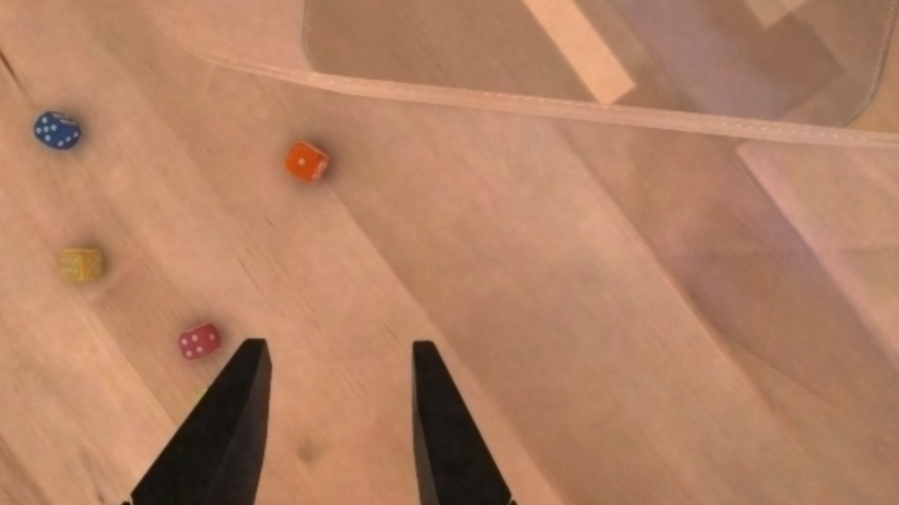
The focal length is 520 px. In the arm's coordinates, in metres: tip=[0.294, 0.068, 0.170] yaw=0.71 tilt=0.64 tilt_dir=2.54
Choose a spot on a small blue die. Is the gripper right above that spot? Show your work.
Small blue die: at (57, 136)
Going straight down, the gripper lands at: (418, 262)
Gap right in the image: about -0.172 m
Gap up in the image: about 0.057 m
Image right, in the arm's axes = (cos(yaw), sin(yaw)) = (cos(0.71), sin(0.71)) = (0.758, 0.652)
Image up, in the arm's axes = (-sin(yaw), cos(yaw)) = (-0.652, 0.758)
Move = gap right * image right + gap up * image up = -0.172 * (0.758, 0.652) + 0.057 * (-0.652, 0.758) = (-0.168, -0.069) m
New position = tip + move = (0.294, 0.068) + (-0.168, -0.069) = (0.126, -0.001) m
Distance to move = sqrt((-0.168)^2 + (-0.069)^2) = 0.182 m
Lined up (within 0.02 m)? 0.182 >= 0.02, so no
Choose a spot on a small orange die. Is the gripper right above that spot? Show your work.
Small orange die: at (302, 167)
Going straight down, the gripper lands at: (418, 262)
Gap right in the image: about -0.049 m
Gap up in the image: about 0.042 m
Image right, in the arm's axes = (cos(yaw), sin(yaw)) = (cos(0.71), sin(0.71)) = (0.758, 0.652)
Image up, in the arm's axes = (-sin(yaw), cos(yaw)) = (-0.652, 0.758)
Move = gap right * image right + gap up * image up = -0.049 * (0.758, 0.652) + 0.042 * (-0.652, 0.758) = (-0.065, 0.000) m
New position = tip + move = (0.294, 0.068) + (-0.065, 0.000) = (0.229, 0.068) m
Distance to move = sqrt((-0.065)^2 + 0.000^2) = 0.065 m
Lined up (within 0.02 m)? 0.065 >= 0.02, so no
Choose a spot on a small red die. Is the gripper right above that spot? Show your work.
Small red die: at (203, 340)
Going straight down, the gripper lands at: (418, 262)
Gap right in the image: about -0.099 m
Gap up in the image: about -0.039 m
Image right, in the arm's axes = (cos(yaw), sin(yaw)) = (cos(0.71), sin(0.71)) = (0.758, 0.652)
Image up, in the arm's axes = (-sin(yaw), cos(yaw)) = (-0.652, 0.758)
Move = gap right * image right + gap up * image up = -0.099 * (0.758, 0.652) + (-0.039) * (-0.652, 0.758) = (-0.050, -0.094) m
New position = tip + move = (0.294, 0.068) + (-0.050, -0.094) = (0.244, -0.026) m
Distance to move = sqrt((-0.050)^2 + (-0.094)^2) = 0.106 m
Lined up (within 0.02 m)? 0.106 >= 0.02, so no
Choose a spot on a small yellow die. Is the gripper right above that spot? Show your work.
Small yellow die: at (74, 268)
Going straight down, the gripper lands at: (418, 262)
Gap right in the image: about -0.167 m
Gap up in the image: about -0.007 m
Image right, in the arm's axes = (cos(yaw), sin(yaw)) = (cos(0.71), sin(0.71)) = (0.758, 0.652)
Image up, in the arm's axes = (-sin(yaw), cos(yaw)) = (-0.652, 0.758)
Move = gap right * image right + gap up * image up = -0.167 * (0.758, 0.652) + (-0.007) * (-0.652, 0.758) = (-0.122, -0.114) m
New position = tip + move = (0.294, 0.068) + (-0.122, -0.114) = (0.172, -0.046) m
Distance to move = sqrt((-0.122)^2 + (-0.114)^2) = 0.167 m
Lined up (within 0.02 m)? 0.167 >= 0.02, so no
